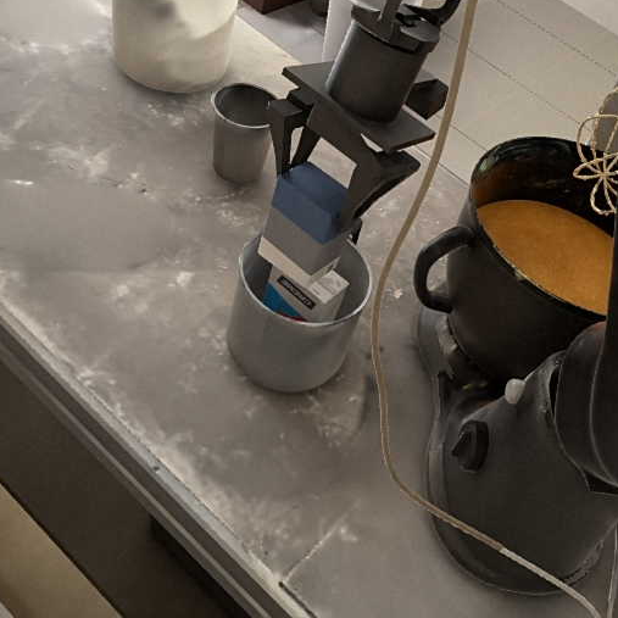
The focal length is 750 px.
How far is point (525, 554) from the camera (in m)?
0.626
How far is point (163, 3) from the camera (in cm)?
87.5
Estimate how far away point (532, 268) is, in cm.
72.8
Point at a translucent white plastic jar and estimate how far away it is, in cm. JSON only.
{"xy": [151, 39], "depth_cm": 91.2}
